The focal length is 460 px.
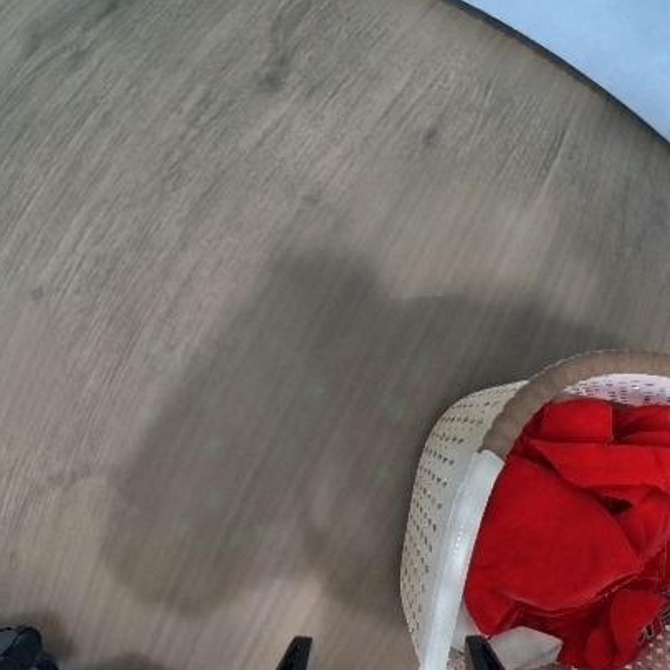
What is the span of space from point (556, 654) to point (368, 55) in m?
0.49

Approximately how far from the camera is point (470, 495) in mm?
155

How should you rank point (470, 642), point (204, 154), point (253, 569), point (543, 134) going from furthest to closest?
point (543, 134)
point (204, 154)
point (253, 569)
point (470, 642)

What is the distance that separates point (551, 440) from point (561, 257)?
15.3 cm

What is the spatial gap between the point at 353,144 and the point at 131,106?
185 millimetres

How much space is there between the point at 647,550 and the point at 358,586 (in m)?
0.21

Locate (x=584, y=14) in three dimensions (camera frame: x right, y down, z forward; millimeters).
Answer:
(196, -276, 277)

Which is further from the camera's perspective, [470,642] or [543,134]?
[543,134]

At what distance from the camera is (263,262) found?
1.025ft

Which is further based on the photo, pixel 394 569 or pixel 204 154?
pixel 204 154

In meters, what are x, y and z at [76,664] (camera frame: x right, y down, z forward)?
(-0.221, 0.258, 0.265)

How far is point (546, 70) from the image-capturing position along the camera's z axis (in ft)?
1.16

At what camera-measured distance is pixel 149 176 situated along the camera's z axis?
315 millimetres

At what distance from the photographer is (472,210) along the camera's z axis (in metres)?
0.33

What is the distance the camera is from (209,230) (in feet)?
1.03

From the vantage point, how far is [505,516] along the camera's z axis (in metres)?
0.24

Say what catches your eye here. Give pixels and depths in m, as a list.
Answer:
- red clothing [614, 469]: 0.232 m

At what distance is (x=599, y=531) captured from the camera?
0.739 feet
